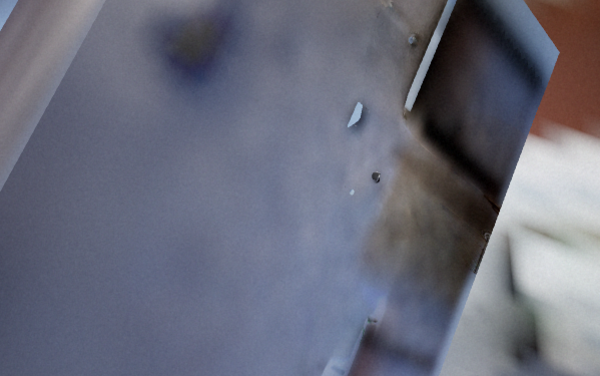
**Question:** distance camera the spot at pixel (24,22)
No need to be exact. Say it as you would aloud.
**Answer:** Nine feet

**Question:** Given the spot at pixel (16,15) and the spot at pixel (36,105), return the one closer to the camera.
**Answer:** The spot at pixel (36,105)

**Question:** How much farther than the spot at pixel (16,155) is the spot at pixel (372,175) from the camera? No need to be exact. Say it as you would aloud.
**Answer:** Three feet

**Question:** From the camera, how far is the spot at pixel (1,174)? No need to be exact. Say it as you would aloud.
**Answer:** Five feet

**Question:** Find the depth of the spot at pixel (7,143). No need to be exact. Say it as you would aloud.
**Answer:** Six feet

